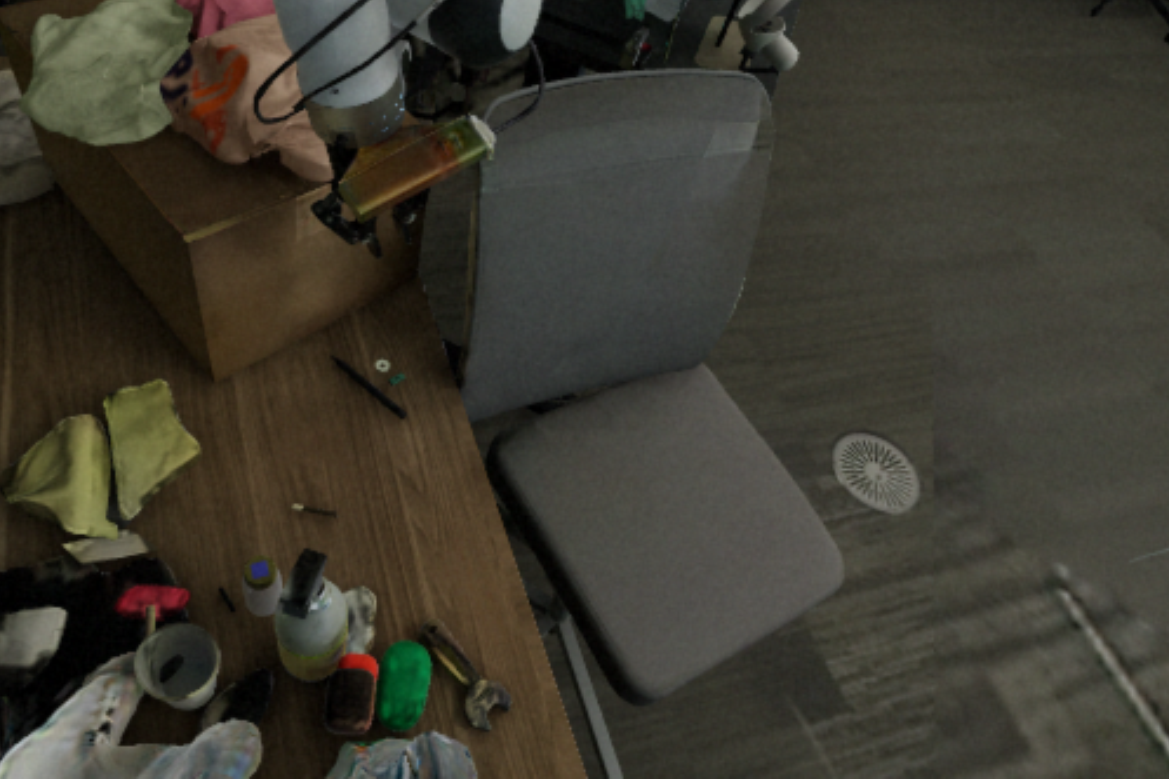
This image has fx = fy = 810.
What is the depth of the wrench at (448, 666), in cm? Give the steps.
Real size: about 10.9 cm
Edges: (419, 635), (489, 710)
Apparent size = sqrt((489 - 419)^2 + (710 - 635)^2) = 103 px
Depth = focal length * real size / apparent size = 810 * 10.9 / 103 = 85.7 cm
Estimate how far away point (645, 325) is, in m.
1.18
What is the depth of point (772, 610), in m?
1.14
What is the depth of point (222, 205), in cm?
88.6
